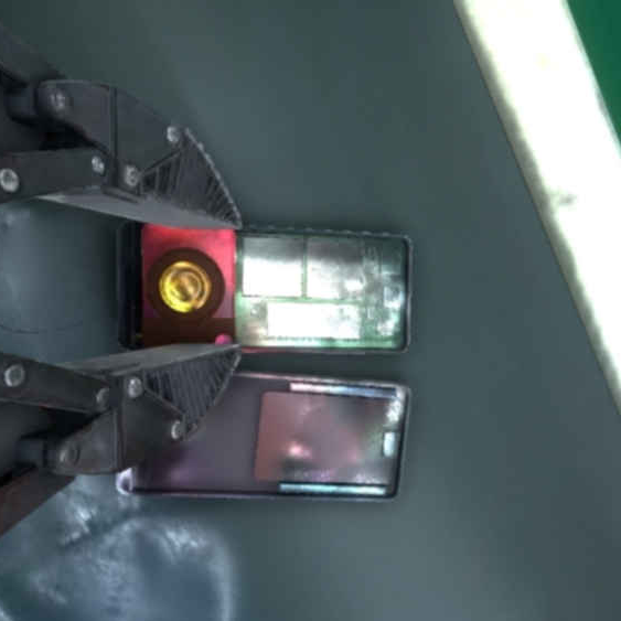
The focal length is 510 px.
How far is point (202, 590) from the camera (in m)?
0.21
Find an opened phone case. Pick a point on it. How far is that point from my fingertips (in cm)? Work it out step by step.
Where the fingertips would meet: pixel (214, 287), depth ≈ 19.3 cm
Opened phone case: pixel (328, 292), depth ≈ 20.6 cm
Ahead = object depth − fingertip depth = 20.6 − 19.3 = 1.3 cm
Right of the fingertips ≈ 4.2 cm
Down from the fingertips ≈ 0.2 cm
Total distance = √(ahead² + right² + down²) = √(1.3² + 4.2² + 0.2²) = 4.4 cm
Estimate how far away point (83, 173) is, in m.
0.11
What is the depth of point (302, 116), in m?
0.21
